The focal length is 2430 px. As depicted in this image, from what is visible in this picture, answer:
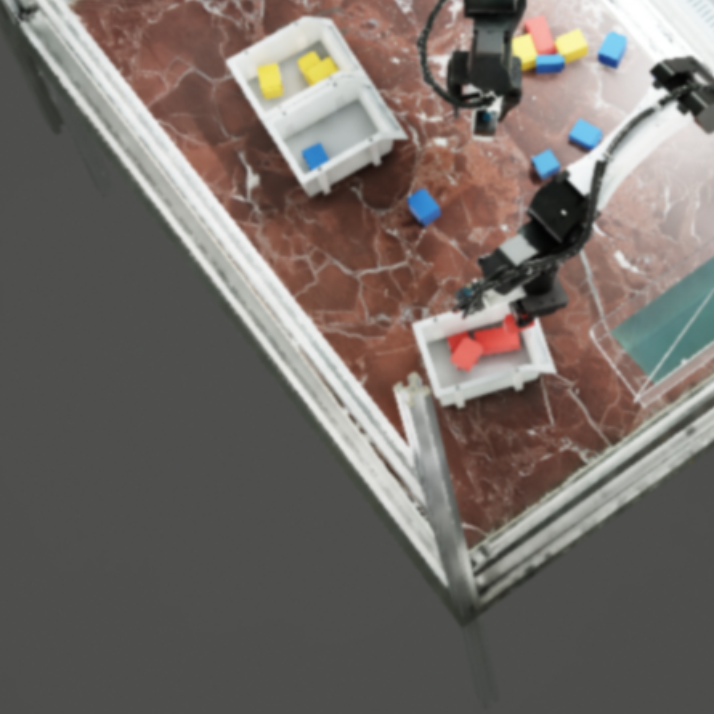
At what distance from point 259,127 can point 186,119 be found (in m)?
0.115

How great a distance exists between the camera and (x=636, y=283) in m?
3.602

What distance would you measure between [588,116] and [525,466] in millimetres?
562

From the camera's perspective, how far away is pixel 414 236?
3.661m

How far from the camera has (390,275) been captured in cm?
364.4

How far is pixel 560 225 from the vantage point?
3.238m

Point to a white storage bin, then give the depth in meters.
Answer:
(329, 119), 3.735 meters

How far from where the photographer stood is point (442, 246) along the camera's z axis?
3.651 meters

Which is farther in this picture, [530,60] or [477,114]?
[530,60]

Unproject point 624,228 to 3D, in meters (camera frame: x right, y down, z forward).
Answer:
(0.400, -0.192, 3.632)

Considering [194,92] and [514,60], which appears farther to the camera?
[194,92]

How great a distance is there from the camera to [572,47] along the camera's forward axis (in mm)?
3704

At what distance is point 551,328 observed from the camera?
141.41 inches

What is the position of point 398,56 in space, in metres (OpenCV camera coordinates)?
(0.065, -0.466, 3.762)

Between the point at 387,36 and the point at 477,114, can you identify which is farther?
the point at 387,36

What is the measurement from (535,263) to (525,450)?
392mm

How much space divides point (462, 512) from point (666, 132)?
0.647 metres

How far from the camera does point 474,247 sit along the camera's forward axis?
11.960 ft
